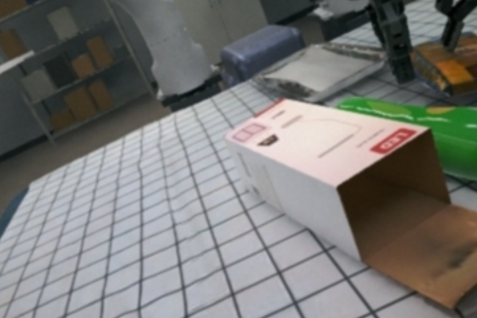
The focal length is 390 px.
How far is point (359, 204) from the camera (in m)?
0.390
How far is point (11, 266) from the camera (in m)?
0.593
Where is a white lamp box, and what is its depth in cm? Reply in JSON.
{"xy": [383, 188], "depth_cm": 39.7}
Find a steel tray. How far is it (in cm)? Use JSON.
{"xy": [305, 92], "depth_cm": 70.1}
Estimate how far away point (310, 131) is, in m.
0.392
